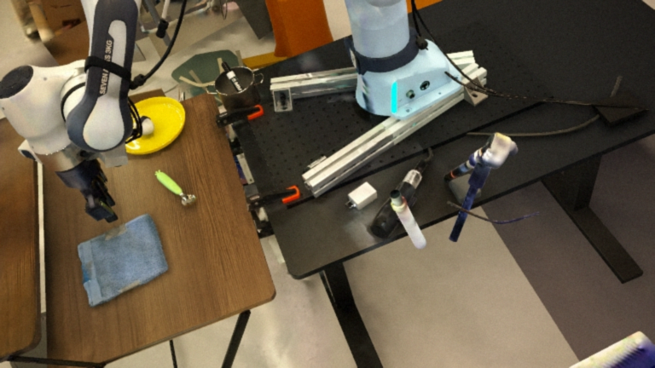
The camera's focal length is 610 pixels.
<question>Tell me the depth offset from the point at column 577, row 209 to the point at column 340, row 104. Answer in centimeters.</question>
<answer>Roughly -54 cm.</answer>
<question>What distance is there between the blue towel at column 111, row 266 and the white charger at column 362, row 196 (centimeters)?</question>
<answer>Roughly 54 cm.</answer>
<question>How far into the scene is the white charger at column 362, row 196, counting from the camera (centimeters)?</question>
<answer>Roughly 118 cm.</answer>
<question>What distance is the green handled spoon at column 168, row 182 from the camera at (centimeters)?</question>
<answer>Roughly 134 cm.</answer>
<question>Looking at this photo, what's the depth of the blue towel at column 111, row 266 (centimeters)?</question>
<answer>Roughly 124 cm.</answer>
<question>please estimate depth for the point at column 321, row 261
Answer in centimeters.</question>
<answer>Roughly 113 cm.</answer>
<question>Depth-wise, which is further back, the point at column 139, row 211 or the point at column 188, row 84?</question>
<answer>The point at column 188, row 84.</answer>
